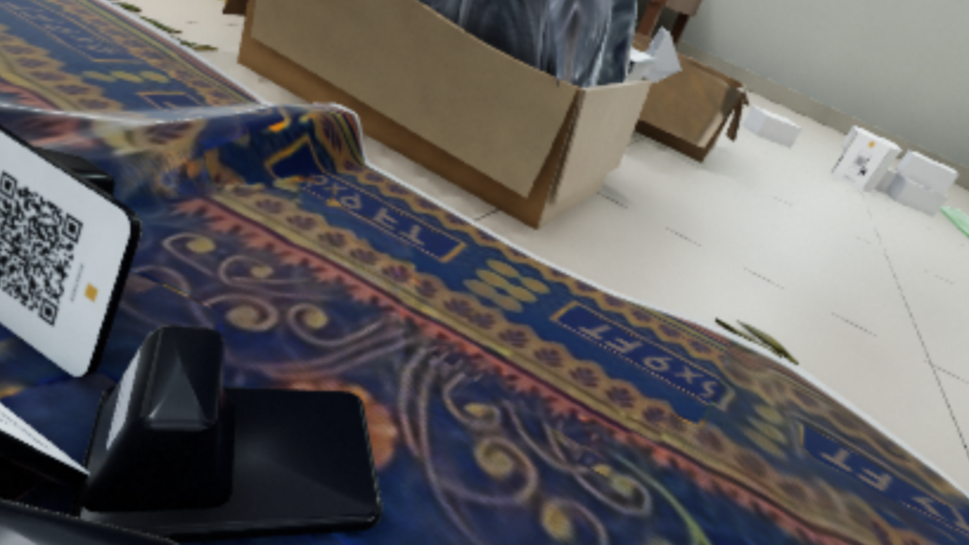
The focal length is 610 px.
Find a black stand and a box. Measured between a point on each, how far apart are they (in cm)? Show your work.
Black stand: at (164, 408), depth ≈ 25.9 cm
Box: at (858, 171), depth ≈ 193.8 cm
Difference across the image ≈ 133.3 cm
Depth difference = 193.8 − 25.9 = 167.9 cm
Total distance = √(difference across the image² + depth difference²) = √(133.3² + 167.9²) = 214.4 cm
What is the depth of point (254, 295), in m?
0.439
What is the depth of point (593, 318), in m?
0.595
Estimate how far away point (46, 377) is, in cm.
32.3
